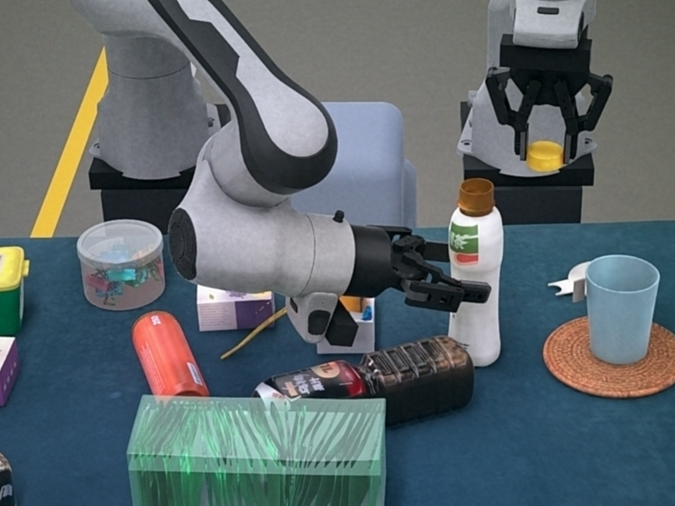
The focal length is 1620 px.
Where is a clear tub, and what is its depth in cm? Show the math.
Position in the image: (116, 290)
Edge pixels: (83, 287), (164, 278)
Size in the image = √((164 − 83)² + (287 − 278)²) = 81 px
Actual size ≈ 9.6 cm
Distance from the camera = focal length × actual size / size in the image = 1620 × 9.6 / 81 = 192.0 cm
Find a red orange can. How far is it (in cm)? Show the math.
Position in the image: (163, 370)
Edge pixels: (143, 369), (189, 350)
Size in the image = √((189 − 143)² + (369 − 350)²) = 50 px
Actual size ≈ 5.4 cm
Distance from the camera = focal length × actual size / size in the image = 1620 × 5.4 / 50 = 175.0 cm
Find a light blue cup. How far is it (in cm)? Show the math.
Position in the image: (609, 302)
Edge pixels: (602, 360), (621, 255)
Size in the image = √((621 − 602)² + (360 − 255)²) = 107 px
Actual size ≈ 11.7 cm
Distance from the camera = focal length × actual size / size in the image = 1620 × 11.7 / 107 = 177.1 cm
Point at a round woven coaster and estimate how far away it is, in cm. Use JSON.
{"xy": [663, 345], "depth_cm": 180.7}
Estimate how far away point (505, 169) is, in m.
2.133
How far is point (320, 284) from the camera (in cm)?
163.8
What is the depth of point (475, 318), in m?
1.766
